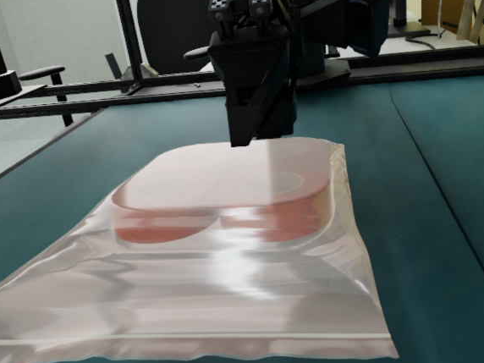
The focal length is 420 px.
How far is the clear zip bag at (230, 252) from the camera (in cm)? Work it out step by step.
Physical size: about 14.0 cm
Edges: (25, 263), (365, 246)
Apparent size = sqrt((365 - 25)^2 + (263 - 246)^2) = 340 px
Distance = focal length * physical size / apparent size = 420 * 14.0 / 340 = 17.3 cm
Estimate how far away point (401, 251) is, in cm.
27.9
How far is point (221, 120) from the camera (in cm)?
59.2
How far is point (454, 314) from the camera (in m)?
0.225
